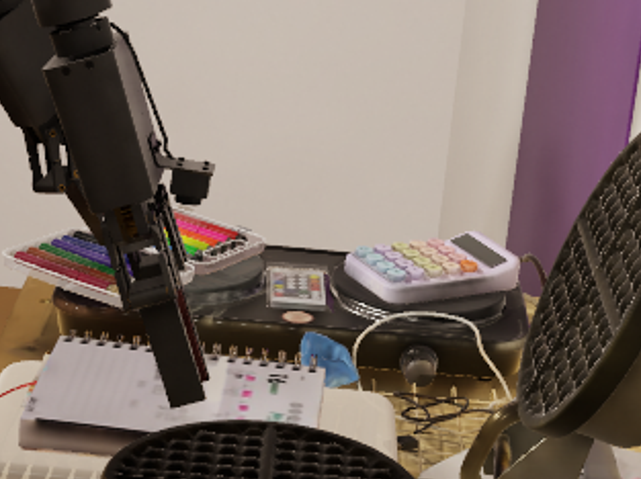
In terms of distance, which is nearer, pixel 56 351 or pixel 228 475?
pixel 228 475

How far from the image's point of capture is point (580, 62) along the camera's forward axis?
2.356 meters

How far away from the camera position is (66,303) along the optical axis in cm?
169.2

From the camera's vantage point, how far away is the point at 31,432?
1387mm

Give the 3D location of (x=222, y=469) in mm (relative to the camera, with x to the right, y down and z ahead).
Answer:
(-57, 133, 1124)

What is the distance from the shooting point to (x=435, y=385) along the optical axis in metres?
1.716

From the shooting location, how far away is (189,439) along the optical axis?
1.162 m

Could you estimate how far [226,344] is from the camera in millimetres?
1699

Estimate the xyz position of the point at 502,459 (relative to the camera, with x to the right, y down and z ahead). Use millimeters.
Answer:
(104, 125, 1099)

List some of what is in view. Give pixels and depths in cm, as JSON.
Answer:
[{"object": "plastic marker case", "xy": [248, 250], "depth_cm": 179.6}, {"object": "lavender calculator", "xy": [433, 260], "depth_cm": 177.1}]

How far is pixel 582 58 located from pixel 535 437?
1271 mm

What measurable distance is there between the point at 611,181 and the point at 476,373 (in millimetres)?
614

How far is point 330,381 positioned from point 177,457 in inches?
19.56

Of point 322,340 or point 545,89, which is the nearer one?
point 322,340

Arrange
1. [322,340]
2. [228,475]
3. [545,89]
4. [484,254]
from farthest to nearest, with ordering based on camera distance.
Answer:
[545,89] → [484,254] → [322,340] → [228,475]

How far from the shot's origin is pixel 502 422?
3.535 feet

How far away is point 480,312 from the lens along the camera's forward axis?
1734 mm

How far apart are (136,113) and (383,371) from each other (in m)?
0.604
